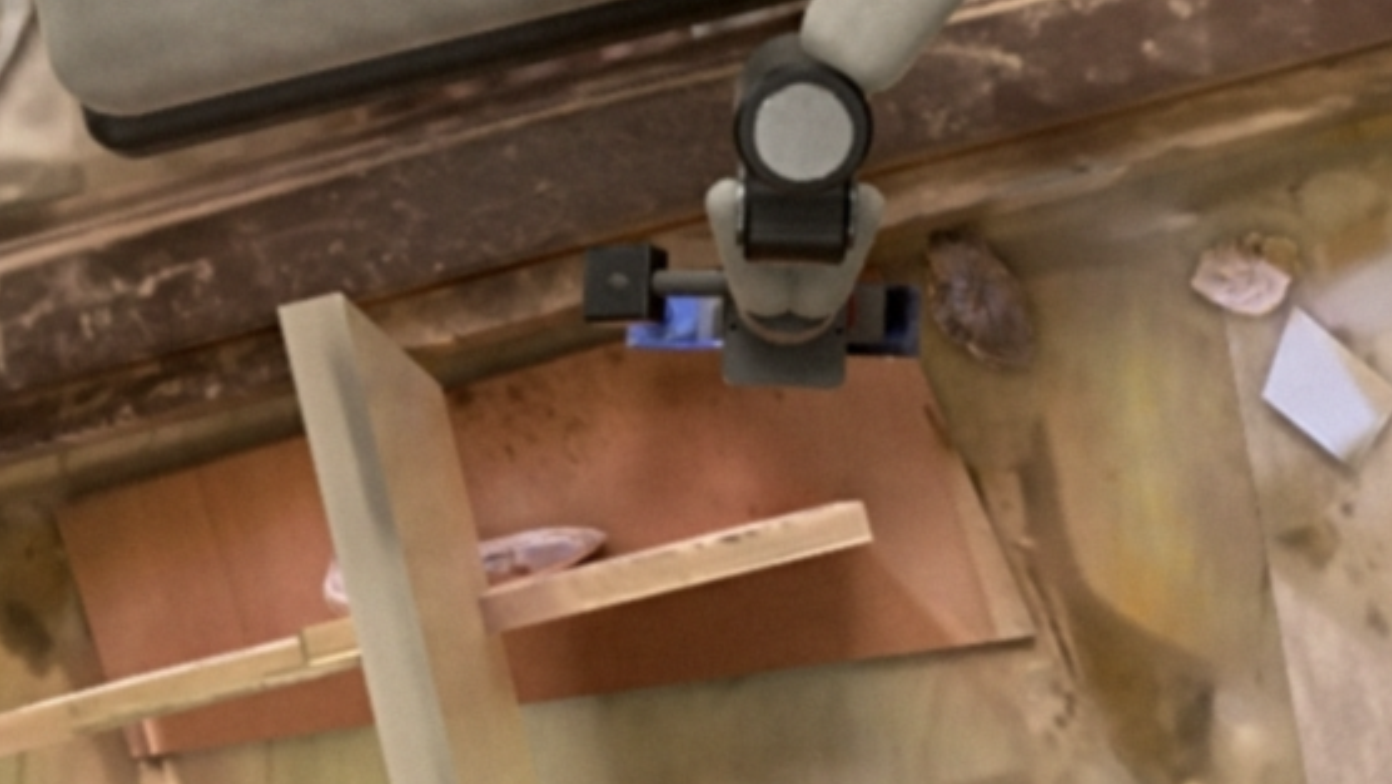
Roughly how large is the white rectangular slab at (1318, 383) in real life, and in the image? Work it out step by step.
Real size ~ 8.1 cm
Edges: (1278, 350), (1379, 433)
Size in pixels = sqrt((1379 - 1278)**2 + (433 - 350)**2) = 131 px
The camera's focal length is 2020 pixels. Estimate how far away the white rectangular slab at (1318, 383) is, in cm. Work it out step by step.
Distance from the camera = focal length * real size / size in pixels = 2020 * 8.1 / 131 = 124.9 cm
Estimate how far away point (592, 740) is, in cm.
129.3
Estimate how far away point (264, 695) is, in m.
1.285
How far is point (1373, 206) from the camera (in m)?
1.308
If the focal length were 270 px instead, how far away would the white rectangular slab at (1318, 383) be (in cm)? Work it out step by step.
Distance from the camera = focal length * real size / size in pixels = 270 * 8.1 / 131 = 16.7 cm
